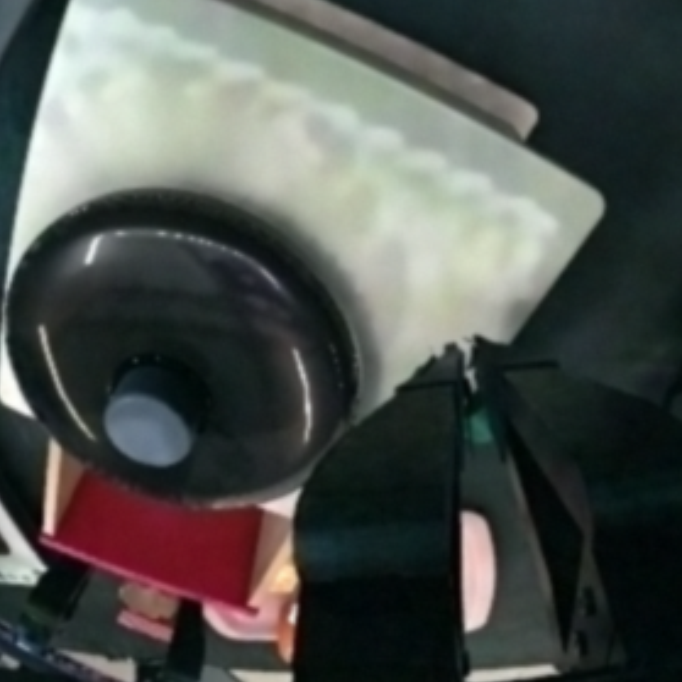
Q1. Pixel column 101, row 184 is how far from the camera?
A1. about 15.6 centimeters

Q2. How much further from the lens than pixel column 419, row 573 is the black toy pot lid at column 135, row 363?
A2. about 9.0 centimeters

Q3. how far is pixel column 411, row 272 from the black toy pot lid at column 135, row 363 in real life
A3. about 7.9 centimeters

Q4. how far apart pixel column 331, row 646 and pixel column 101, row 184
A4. about 13.5 centimeters

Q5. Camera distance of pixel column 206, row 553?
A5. about 29.9 centimeters

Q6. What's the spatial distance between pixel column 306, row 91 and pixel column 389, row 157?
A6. about 2.6 centimeters

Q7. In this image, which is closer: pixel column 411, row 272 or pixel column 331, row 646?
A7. pixel column 331, row 646

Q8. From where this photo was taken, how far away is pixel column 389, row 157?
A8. about 14.8 centimeters

